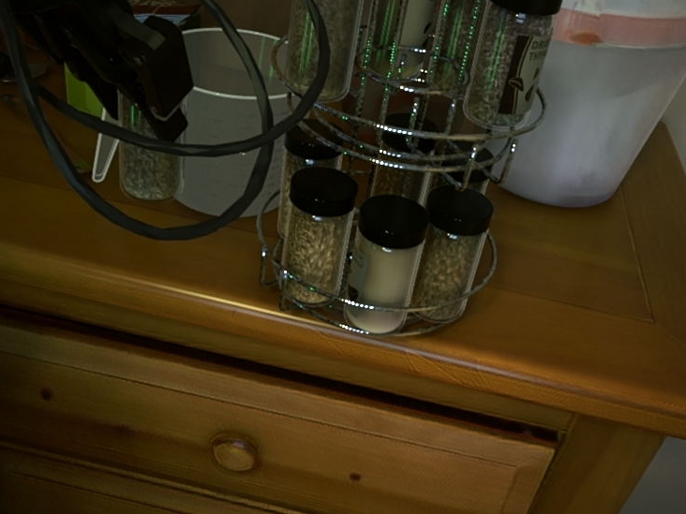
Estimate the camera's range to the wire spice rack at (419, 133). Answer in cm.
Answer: 40.2 cm.
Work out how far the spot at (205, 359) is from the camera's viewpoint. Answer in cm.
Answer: 64.1 cm.
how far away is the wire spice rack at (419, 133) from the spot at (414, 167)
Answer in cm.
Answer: 3.3 cm.
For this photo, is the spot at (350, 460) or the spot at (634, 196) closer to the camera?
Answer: The spot at (350, 460).
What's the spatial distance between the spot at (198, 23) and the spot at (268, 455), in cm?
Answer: 43.5 cm.
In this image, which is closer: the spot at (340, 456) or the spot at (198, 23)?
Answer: The spot at (340, 456).
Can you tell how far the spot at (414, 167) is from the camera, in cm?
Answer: 43.1 cm.
